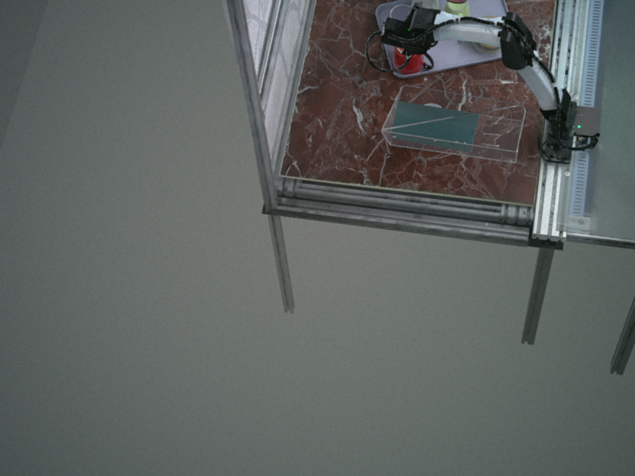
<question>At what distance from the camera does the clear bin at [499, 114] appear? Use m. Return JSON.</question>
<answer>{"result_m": 3.42}</answer>
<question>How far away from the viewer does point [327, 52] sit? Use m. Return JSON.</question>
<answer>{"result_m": 3.97}</answer>
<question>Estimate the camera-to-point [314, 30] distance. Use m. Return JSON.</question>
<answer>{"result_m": 4.01}</answer>
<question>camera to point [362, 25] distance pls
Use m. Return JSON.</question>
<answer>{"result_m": 4.01}</answer>
